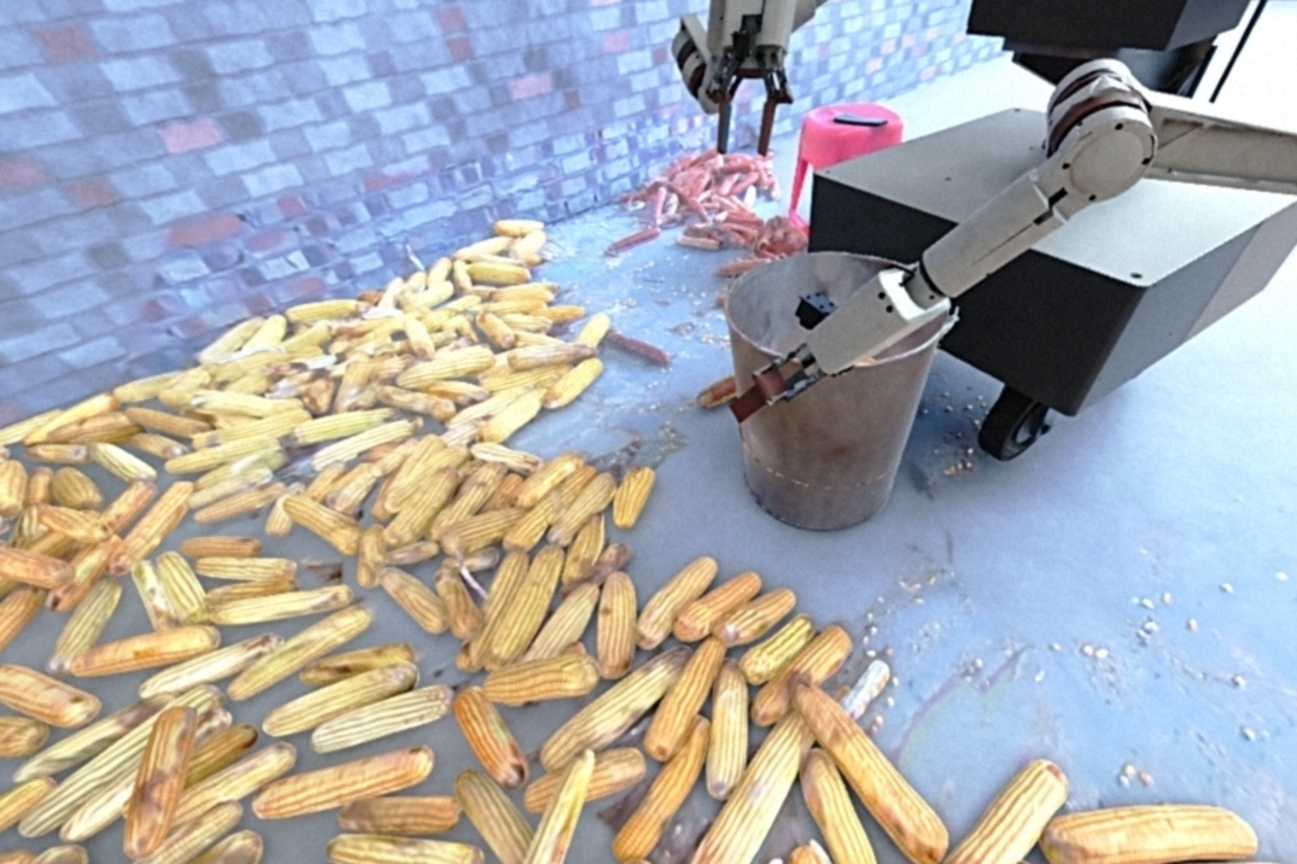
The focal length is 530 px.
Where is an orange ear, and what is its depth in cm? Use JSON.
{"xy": [664, 724], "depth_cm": 65.4}
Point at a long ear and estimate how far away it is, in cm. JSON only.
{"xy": [874, 783], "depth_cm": 58.0}
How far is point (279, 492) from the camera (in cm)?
101.6
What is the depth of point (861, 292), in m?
0.39
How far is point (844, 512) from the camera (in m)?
0.84
